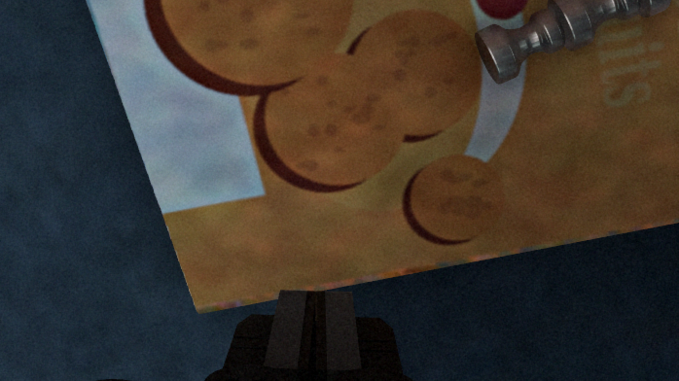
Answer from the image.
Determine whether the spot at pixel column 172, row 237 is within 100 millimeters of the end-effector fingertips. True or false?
true
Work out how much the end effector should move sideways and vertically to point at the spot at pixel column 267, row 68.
left by 11 millimeters and up by 50 millimeters
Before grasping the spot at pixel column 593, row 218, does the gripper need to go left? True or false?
false
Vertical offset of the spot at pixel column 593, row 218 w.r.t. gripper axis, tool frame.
up by 16 millimeters
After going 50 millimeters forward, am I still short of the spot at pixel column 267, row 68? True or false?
false
